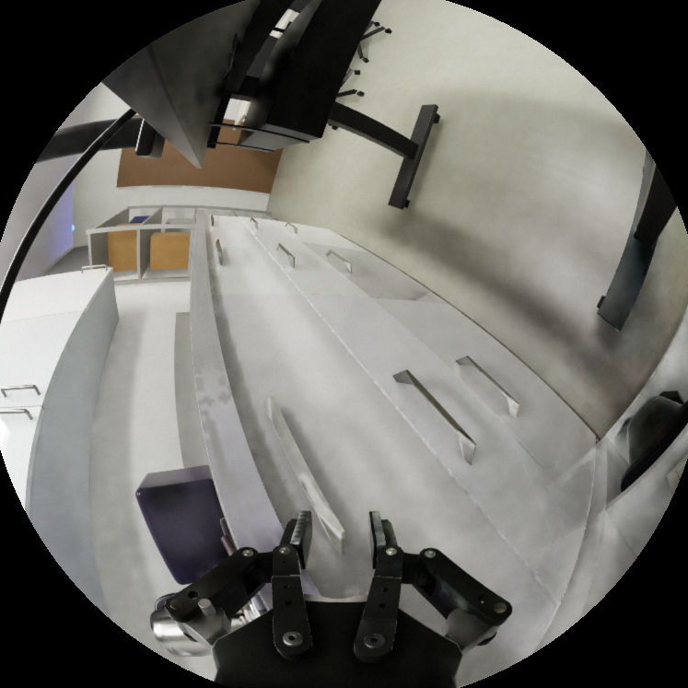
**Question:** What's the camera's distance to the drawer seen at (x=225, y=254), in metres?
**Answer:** About 0.598 metres.

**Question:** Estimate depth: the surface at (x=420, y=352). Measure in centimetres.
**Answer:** That's 45.8 centimetres.

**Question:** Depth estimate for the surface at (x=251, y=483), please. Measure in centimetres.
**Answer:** About 15.7 centimetres.

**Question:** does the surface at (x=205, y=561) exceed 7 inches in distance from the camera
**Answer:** yes

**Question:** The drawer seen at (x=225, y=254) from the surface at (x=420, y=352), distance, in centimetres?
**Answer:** I get 55.7 centimetres.

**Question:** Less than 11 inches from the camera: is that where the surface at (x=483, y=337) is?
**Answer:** no

